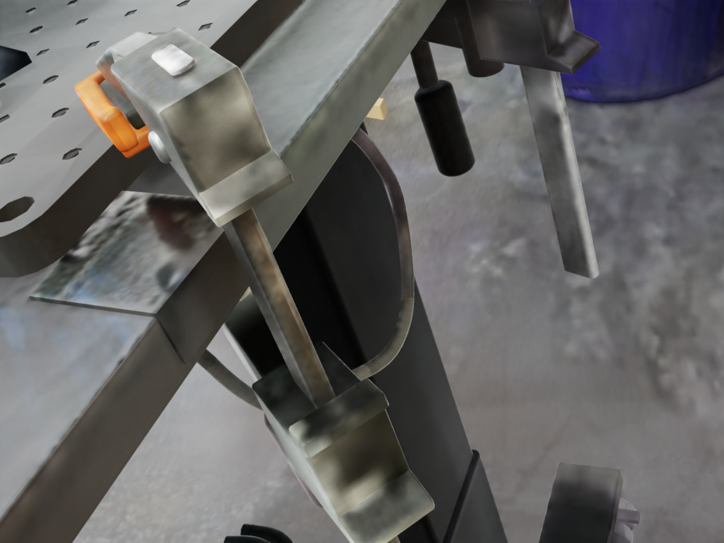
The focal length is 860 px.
Let me check the distance from the spot at pixel (512, 467) to the spot at pixel (489, 397). (Unit: feet) Answer in a sentence.
It comes to 0.4 feet.
Let me check the distance from the spot at pixel (221, 511) to the spot at pixel (666, 6). (Unit: feet) Answer in a sentence.
It comes to 4.0 feet.
Let me check the distance from the spot at pixel (242, 483) to the spot at pixel (681, 182). (Unit: feet) Answer in a sentence.
It comes to 3.0 feet.
From the camera's point of view, how much farther is the spot at pixel (681, 182) than the spot at pixel (512, 467), in feet? Tell me briefly.
Around 1.2 feet, I think.
Which is nearest the camera out of the spot at pixel (636, 497) and the spot at pixel (489, 397)? Answer in a sentence.
The spot at pixel (636, 497) is the nearer one.
Say how much deeper the spot at pixel (666, 6) sits than the spot at pixel (221, 511). (Unit: feet) Tell me briefly.
Around 1.3 feet, I think.
camera to the spot at pixel (242, 483) distance pls
(Unit: feet) Tell me briefly.
About 4.2 feet.
